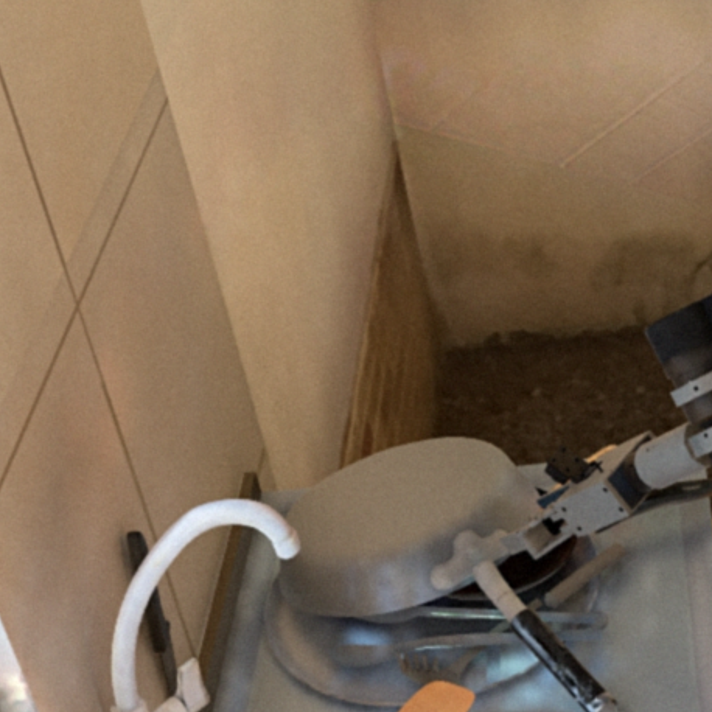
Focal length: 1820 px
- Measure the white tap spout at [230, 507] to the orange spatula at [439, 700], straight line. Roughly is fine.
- about 0.3 m
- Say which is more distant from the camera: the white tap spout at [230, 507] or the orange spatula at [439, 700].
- the orange spatula
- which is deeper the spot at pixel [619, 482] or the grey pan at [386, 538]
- the grey pan at [386, 538]
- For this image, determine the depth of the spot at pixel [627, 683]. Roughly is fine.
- about 1.8 m
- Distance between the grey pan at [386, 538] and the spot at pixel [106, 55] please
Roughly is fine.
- about 0.6 m
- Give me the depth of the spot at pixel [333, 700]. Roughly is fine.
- about 1.8 m
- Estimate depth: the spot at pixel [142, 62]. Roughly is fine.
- about 2.0 m
